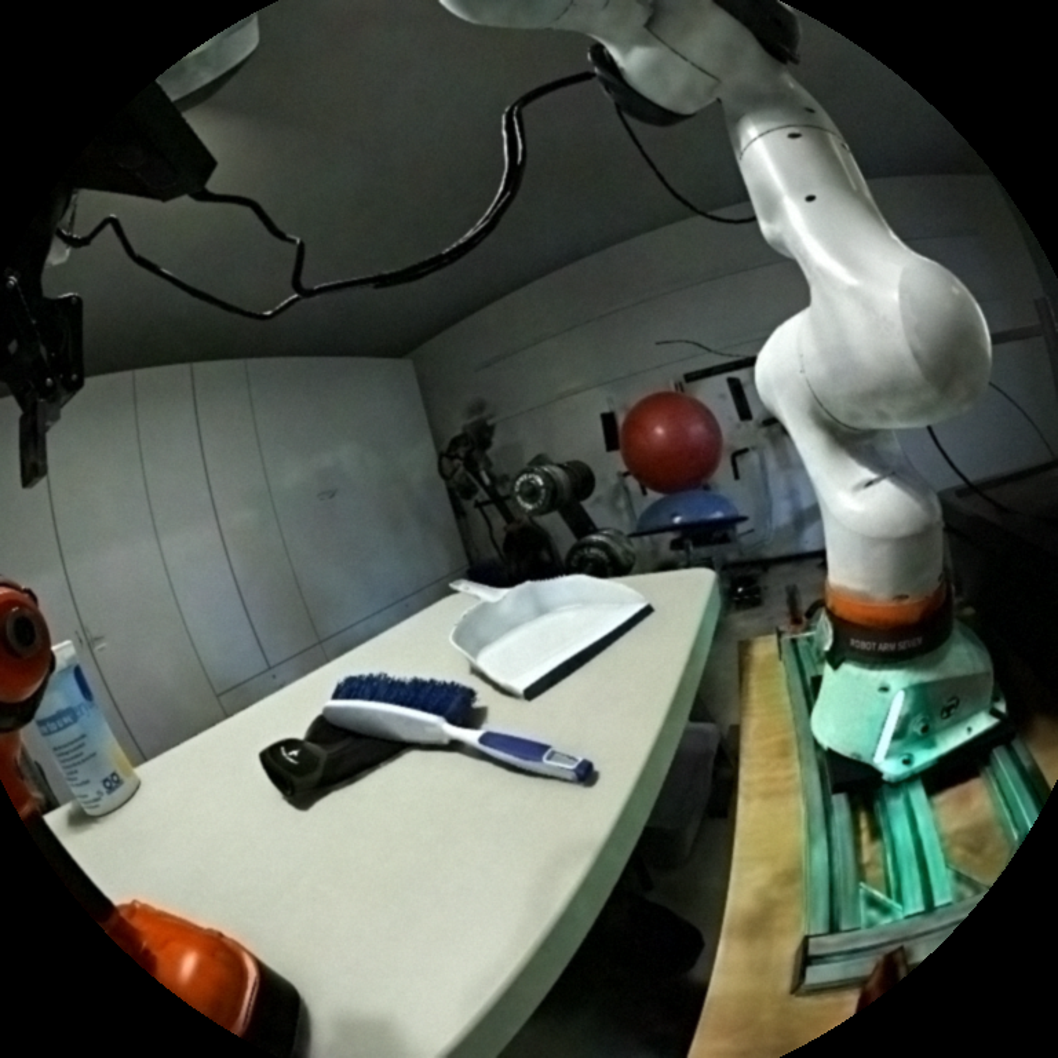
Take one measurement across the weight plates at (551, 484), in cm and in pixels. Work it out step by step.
True size ≈ 12.3 cm
Endpoints: (549, 464), (555, 510)
Apparent size = √((555 - 549)² + (510 - 464)²) = 46 px
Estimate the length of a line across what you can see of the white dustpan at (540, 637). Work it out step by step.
True size ≈ 22.0 cm
Endpoints: (450, 642), (623, 633)
Apparent size = √((623 - 450)² + (642 - 633)²) = 173 px
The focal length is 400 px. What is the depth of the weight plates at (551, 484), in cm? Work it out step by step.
Distance = focal length × true size / apparent size = 400 × 12.3 / 46 = 107.0 cm
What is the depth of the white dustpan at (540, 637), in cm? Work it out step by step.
Distance = focal length × true size / apparent size = 400 × 22.0 / 173 = 50.9 cm
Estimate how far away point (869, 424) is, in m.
0.205
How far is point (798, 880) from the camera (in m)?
0.185
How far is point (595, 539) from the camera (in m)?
1.022
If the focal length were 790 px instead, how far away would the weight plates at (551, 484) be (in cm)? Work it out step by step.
Distance = focal length × true size / apparent size = 790 × 12.3 / 46 = 211.2 cm
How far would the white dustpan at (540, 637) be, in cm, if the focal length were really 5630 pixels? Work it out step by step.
Distance = focal length × true size / apparent size = 5630 × 22.0 / 173 = 716.0 cm
